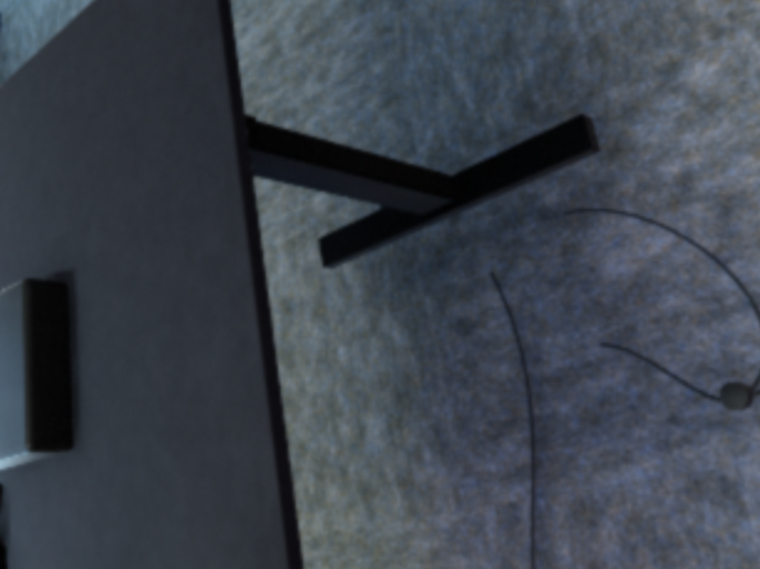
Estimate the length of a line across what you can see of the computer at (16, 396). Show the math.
True span ≈ 20.7 cm
Edge pixels: (16, 283), (16, 464)
Span in pixels = 464 − 283 = 181 px
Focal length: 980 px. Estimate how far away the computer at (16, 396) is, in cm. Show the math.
Distance from the camera = focal length × true span ÷ span in pixels = 980 × 20.7 ÷ 181 = 112.1 cm
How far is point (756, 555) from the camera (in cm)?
133.5
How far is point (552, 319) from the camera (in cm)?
162.1
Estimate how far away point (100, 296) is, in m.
1.124
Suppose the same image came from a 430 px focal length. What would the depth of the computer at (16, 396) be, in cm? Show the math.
Distance from the camera = focal length × true span ÷ span in pixels = 430 × 20.7 ÷ 181 = 49.2 cm
